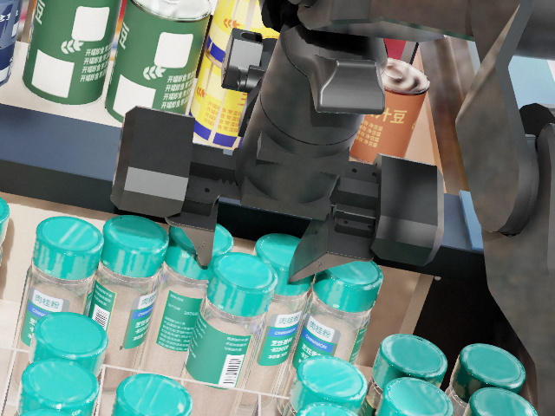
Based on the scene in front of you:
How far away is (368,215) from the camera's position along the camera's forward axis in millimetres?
912

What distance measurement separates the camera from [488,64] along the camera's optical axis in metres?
0.572

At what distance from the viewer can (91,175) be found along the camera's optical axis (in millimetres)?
995

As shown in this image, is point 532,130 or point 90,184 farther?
point 90,184

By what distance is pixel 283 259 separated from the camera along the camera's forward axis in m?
0.996

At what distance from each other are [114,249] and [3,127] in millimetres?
117

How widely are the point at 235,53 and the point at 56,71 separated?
0.466 meters

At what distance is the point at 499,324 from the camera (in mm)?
1064

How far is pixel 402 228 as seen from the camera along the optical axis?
2.930 ft

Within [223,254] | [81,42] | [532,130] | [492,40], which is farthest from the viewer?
[81,42]

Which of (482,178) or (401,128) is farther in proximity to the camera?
(401,128)

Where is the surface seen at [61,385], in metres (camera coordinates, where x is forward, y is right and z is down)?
(0.840, -0.114, 0.093)

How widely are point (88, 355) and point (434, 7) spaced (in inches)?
12.24

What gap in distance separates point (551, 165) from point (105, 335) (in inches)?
16.24

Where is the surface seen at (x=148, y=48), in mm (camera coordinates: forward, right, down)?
(1312, -105, -131)

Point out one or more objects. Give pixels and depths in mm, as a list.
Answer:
- green topped spice jar (244, 311): 965 mm

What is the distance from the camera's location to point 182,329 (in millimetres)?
1010

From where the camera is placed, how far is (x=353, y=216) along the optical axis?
2.991 feet
